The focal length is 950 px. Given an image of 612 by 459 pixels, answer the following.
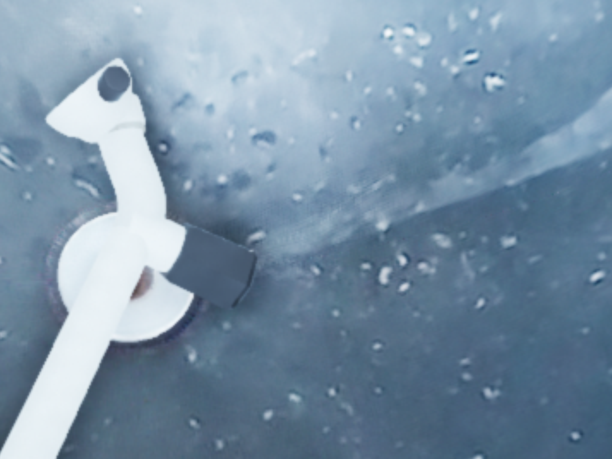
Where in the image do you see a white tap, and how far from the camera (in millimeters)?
[198,271], 391 millimeters

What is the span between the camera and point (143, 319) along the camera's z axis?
1.352ft

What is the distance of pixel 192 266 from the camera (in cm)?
39.0

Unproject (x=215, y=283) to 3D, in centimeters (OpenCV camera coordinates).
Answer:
(-3.8, 2.3, 39.5)

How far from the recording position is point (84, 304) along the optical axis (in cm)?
36.4

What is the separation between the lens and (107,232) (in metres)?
0.42

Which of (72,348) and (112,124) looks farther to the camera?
(112,124)

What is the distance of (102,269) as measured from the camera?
0.37 metres

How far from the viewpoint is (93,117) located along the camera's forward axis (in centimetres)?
38.5

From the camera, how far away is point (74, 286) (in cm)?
41.0

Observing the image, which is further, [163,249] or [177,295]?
[177,295]

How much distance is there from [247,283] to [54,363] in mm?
88

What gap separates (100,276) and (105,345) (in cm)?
2.7

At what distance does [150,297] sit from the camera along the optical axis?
0.42 meters

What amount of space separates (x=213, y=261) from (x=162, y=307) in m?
0.04

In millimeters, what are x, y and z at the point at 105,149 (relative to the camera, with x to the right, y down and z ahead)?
(-83, -33, 395)

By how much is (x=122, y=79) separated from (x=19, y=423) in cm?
13.8
